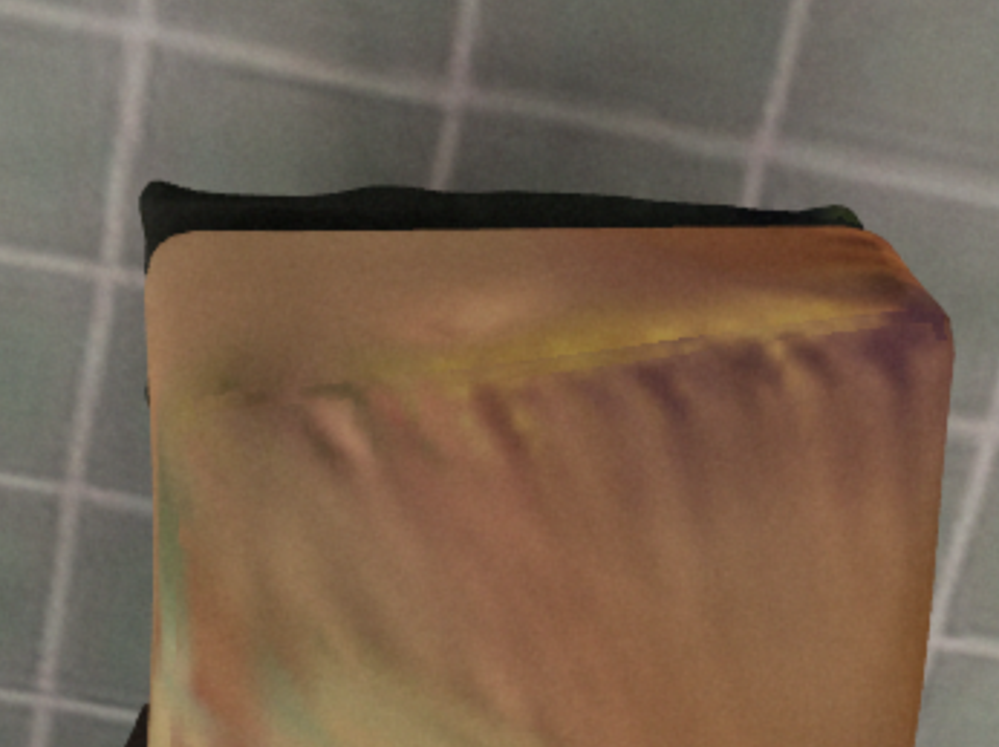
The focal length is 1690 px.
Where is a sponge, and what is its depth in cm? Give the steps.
Position in the image: (397, 399)
Edges: (147, 726), (917, 730)
Span in pixels = sqrt((917 - 147)^2 + (730 - 726)^2) = 770 px
Actual span ≈ 6.1 cm
Depth = focal length * actual span / span in pixels = 1690 * 6.1 / 770 = 13.4 cm
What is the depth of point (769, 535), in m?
0.126
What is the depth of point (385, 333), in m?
0.131
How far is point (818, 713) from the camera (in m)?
0.130
